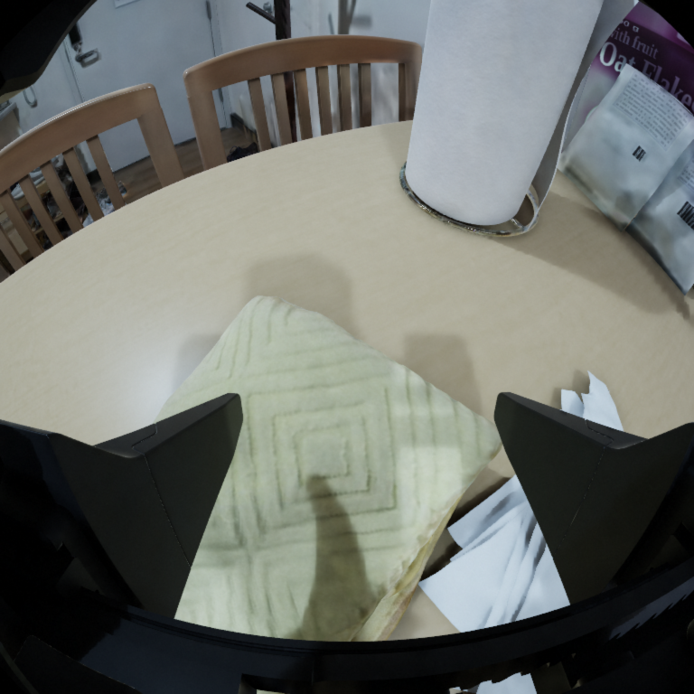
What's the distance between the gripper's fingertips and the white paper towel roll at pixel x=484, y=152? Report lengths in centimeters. 23.4 centimeters.
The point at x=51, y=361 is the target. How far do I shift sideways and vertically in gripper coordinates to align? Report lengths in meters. Left by 0.261 meters, then down by 0.024 meters.
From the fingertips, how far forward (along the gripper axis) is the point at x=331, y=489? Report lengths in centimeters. 1.6 centimeters.
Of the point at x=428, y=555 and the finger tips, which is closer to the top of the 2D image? The finger tips.
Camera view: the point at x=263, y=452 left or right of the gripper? Left.
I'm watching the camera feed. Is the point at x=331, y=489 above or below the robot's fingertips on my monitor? Below.
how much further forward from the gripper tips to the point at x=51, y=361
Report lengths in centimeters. 10.1 centimeters.
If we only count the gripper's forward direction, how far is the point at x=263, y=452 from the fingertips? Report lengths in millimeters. 22 millimeters.
